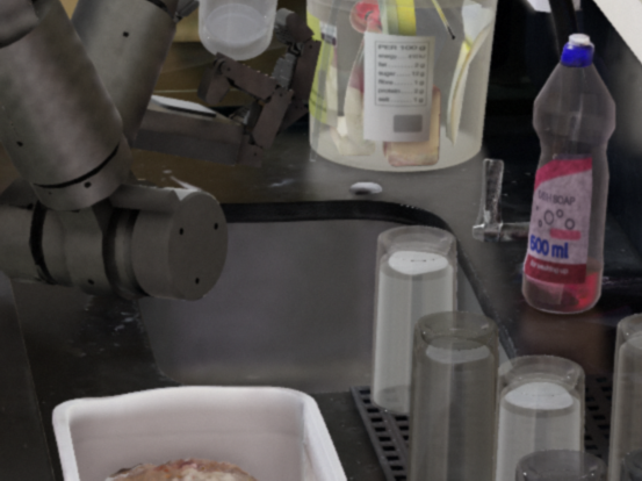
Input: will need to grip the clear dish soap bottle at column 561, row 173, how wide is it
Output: 0.06 m
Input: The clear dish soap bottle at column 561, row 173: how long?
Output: 0.22 m
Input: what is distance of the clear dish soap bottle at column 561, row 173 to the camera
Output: 3.05 m
